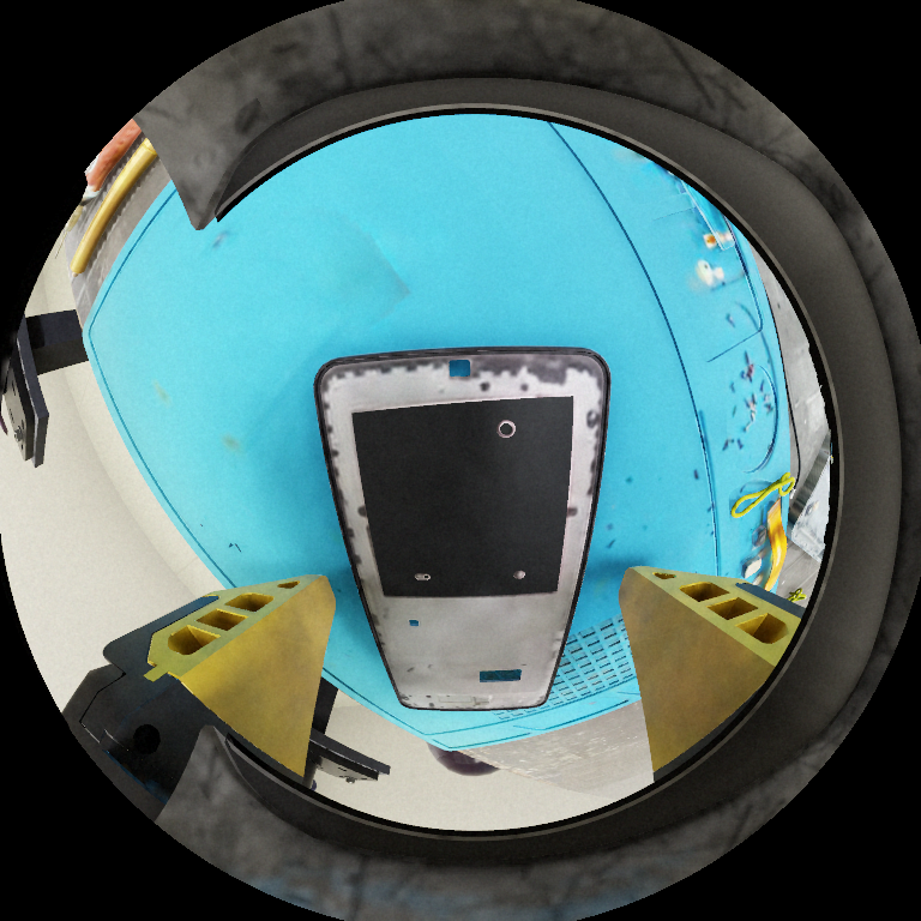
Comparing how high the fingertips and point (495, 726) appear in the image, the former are higher.
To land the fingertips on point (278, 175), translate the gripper 0.057 m to the left, 0.126 m up and 0.014 m forward.
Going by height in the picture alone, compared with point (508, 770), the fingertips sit higher.
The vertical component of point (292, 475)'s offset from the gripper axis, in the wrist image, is 0.033 m up.
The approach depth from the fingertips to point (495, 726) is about 0.007 m.
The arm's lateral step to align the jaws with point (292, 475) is 0.058 m to the left.
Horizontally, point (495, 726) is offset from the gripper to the right.
